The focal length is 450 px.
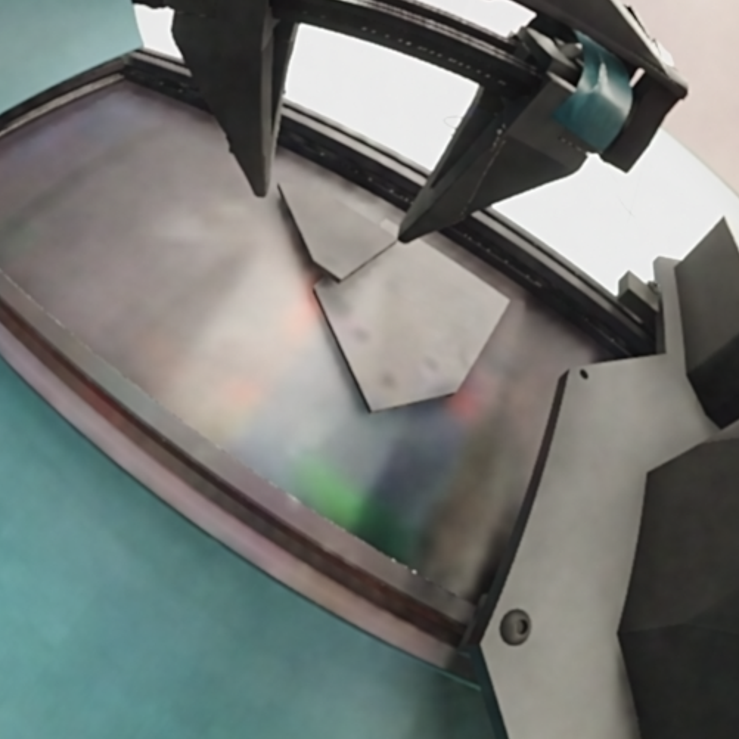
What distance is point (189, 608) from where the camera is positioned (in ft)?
0.318

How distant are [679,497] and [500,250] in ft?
0.491

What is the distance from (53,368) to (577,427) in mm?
152

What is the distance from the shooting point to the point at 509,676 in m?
0.079

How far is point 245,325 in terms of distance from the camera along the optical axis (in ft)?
0.507

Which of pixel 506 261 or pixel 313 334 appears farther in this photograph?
pixel 506 261

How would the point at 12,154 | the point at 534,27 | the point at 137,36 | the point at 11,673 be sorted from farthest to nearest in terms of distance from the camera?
1. the point at 137,36
2. the point at 12,154
3. the point at 534,27
4. the point at 11,673

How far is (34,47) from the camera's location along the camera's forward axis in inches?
5.89

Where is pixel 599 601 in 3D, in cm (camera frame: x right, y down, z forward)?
(5.9, 5.8, 9.4)

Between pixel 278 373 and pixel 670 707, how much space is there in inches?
6.04

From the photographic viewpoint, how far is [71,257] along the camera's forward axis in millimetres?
145

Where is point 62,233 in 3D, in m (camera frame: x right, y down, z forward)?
(-0.125, -0.056, 0.149)

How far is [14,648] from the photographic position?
0.075m

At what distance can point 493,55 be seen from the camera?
3.63 inches

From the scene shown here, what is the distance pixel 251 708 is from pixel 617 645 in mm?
95

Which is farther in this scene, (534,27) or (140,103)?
(140,103)

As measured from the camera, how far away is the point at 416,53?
95 mm

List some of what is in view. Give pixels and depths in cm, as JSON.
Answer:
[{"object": "plate", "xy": [326, 247], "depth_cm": 17.3}]
